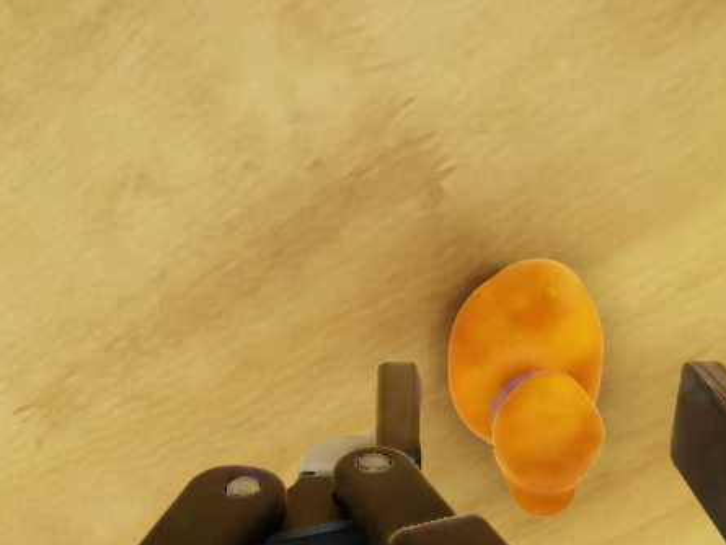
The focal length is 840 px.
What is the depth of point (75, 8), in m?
0.19
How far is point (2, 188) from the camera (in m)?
0.20
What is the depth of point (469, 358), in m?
0.20
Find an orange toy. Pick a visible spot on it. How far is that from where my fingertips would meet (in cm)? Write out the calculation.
Where the fingertips would meet: pixel (541, 399), depth ≈ 16.8 cm
Orange toy: pixel (503, 335), depth ≈ 19.3 cm
Forward = object depth - fingertip depth = 19.3 - 16.8 = 2.5 cm
Right of the fingertips ≈ -0.3 cm
Down from the fingertips ≈ -1.4 cm
Distance = √(forward² + right² + down²) = √(2.5² + (-0.3)² + (-1.4)²) = 2.9 cm
